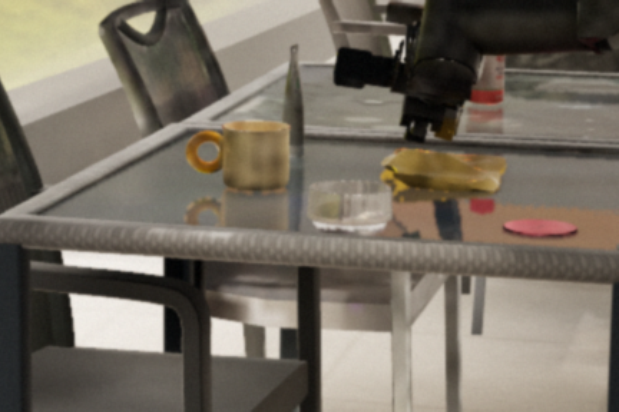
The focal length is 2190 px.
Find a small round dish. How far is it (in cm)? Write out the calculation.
Location: (346, 198)
Edges: (308, 203), (392, 203)
Apparent size = 392 - 308 = 84 px
True size ~ 10.6 cm
Depth = focal length * true size / apparent size = 2190 * 10.6 / 84 = 276.4 cm
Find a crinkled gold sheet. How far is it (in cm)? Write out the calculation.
Location: (485, 179)
Edges: (382, 165), (500, 175)
Apparent size = sqrt((500 - 382)**2 + (175 - 165)**2) = 118 px
True size ~ 16.6 cm
Depth = focal length * true size / apparent size = 2190 * 16.6 / 118 = 308.1 cm
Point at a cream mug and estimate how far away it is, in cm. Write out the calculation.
Location: (254, 155)
Edges: (186, 153), (289, 156)
Apparent size = sqrt((289 - 186)**2 + (156 - 153)**2) = 103 px
True size ~ 14.2 cm
Depth = focal length * true size / apparent size = 2190 * 14.2 / 103 = 301.9 cm
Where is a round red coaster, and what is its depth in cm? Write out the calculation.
Location: (525, 226)
Edges: (503, 227), (575, 227)
Apparent size = 575 - 503 = 72 px
True size ~ 9.1 cm
Depth = focal length * true size / apparent size = 2190 * 9.1 / 72 = 276.8 cm
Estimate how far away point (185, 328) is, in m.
2.804
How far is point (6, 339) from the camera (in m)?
2.751
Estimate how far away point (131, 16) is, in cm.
393.6
